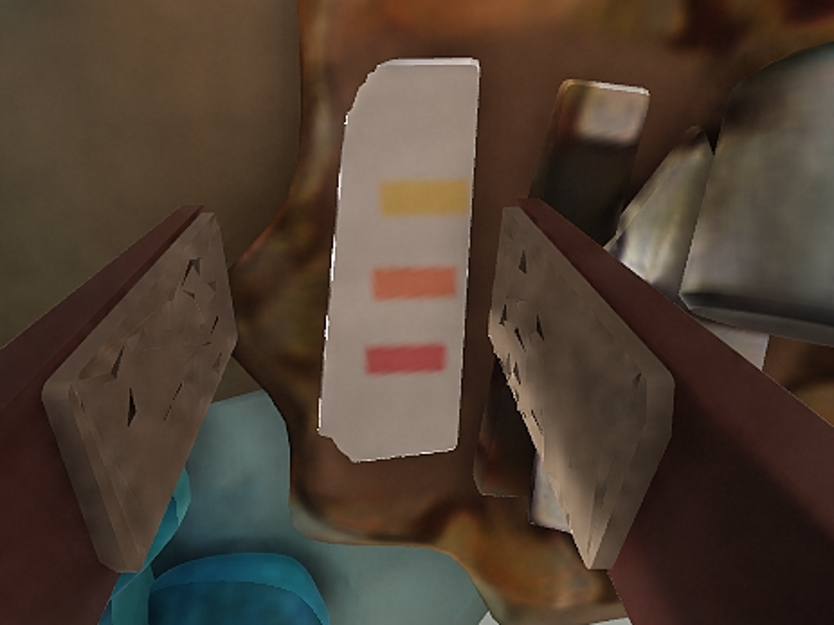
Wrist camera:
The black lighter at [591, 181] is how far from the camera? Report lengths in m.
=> 0.091
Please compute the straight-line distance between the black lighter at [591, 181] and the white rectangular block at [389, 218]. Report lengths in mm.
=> 41
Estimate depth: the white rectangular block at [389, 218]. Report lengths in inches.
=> 3.2
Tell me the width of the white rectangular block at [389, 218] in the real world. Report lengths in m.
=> 0.025
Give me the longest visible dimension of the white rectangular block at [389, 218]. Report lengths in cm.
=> 7.6
